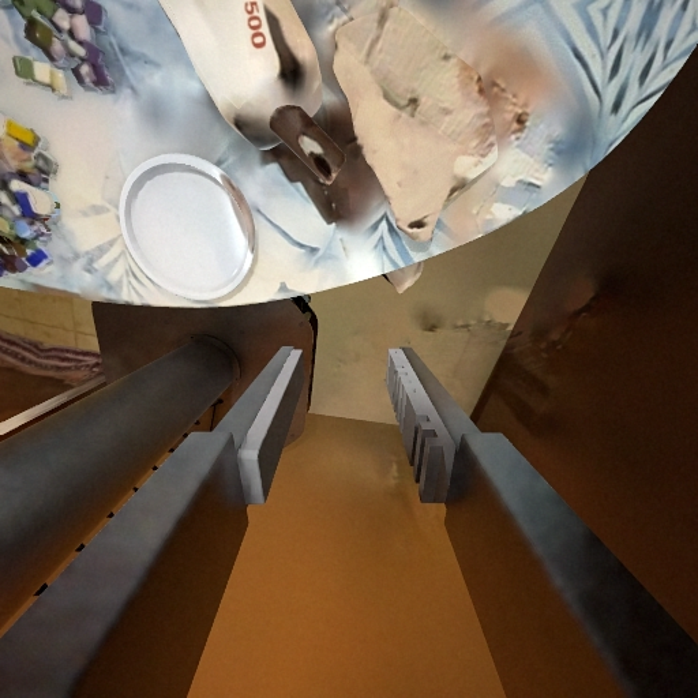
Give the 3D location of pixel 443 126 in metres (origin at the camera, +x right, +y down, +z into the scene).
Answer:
(0.076, -0.179, 0.208)

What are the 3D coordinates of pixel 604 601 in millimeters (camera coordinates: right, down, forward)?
(19, 19, 19)

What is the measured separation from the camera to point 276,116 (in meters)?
0.17

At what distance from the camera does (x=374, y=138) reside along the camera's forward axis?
212 mm

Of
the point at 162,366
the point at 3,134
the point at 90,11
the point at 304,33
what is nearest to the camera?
the point at 304,33

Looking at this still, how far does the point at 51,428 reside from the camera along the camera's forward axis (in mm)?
333

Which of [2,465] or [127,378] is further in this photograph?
[127,378]

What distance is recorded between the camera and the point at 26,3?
0.611 feet

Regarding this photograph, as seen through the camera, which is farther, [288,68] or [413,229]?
[413,229]

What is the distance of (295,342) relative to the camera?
69.4 centimetres

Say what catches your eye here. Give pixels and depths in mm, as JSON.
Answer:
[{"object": "beige rag", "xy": [390, 79], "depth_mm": 197}, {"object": "white glue bottle", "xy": [256, 96], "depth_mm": 159}, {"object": "striped rug", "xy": [18, 353], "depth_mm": 1068}, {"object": "white round lid", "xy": [216, 232], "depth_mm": 237}]

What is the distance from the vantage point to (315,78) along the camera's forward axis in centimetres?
16.7

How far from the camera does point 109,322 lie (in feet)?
2.22

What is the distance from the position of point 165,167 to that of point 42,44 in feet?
0.35

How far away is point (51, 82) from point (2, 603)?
44.9cm

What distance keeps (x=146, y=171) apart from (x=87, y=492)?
37.0 centimetres

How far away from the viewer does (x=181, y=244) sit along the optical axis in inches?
9.49

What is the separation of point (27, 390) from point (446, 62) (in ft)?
4.69
